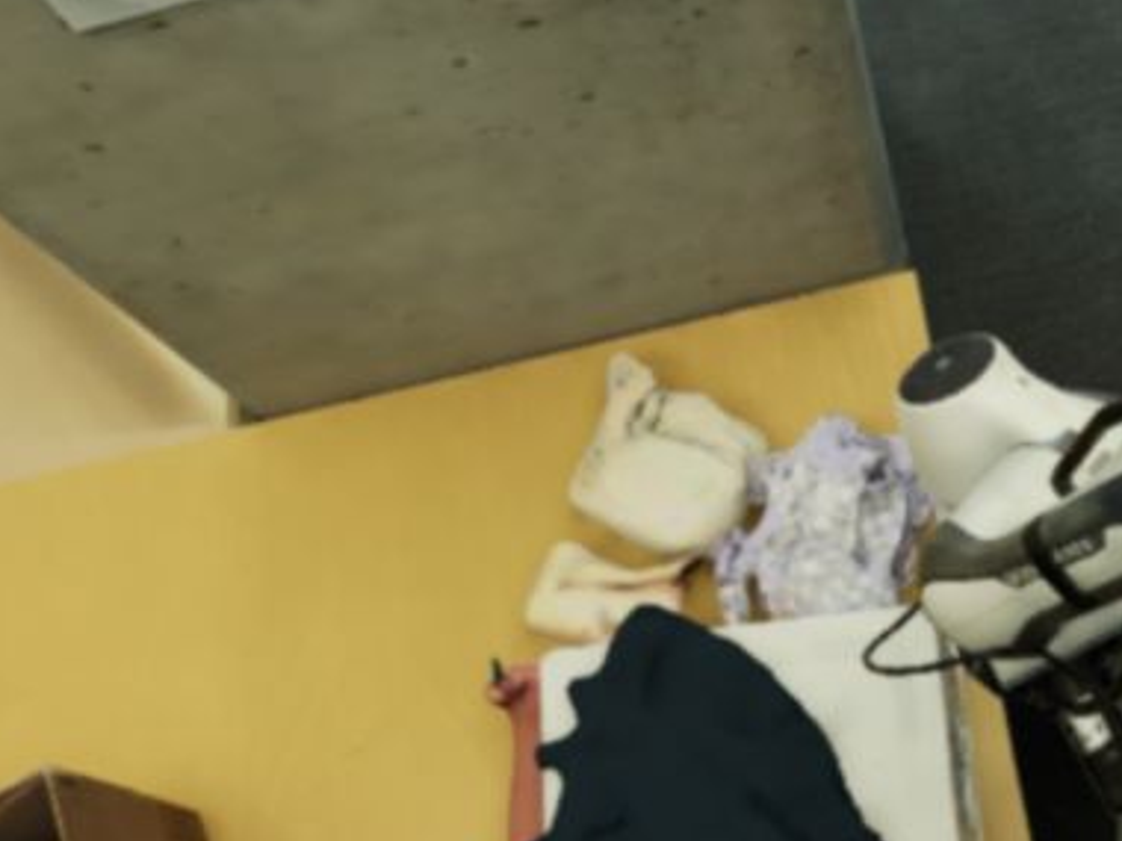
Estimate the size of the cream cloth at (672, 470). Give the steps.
Real size ≈ 17.1 cm
Edge pixels: (599, 431), (746, 510)
Size in the image = √((746 − 599)² + (510 − 431)²) = 167 px
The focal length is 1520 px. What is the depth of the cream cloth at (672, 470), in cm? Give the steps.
Depth = focal length × real size ÷ size in the image = 1520 × 17.1 ÷ 167 = 155.6 cm
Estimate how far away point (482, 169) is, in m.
1.347
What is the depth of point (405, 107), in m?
1.253
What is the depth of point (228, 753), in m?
1.622
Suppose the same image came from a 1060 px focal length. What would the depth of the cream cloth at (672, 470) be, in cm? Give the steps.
Depth = focal length × real size ÷ size in the image = 1060 × 17.1 ÷ 167 = 108.5 cm
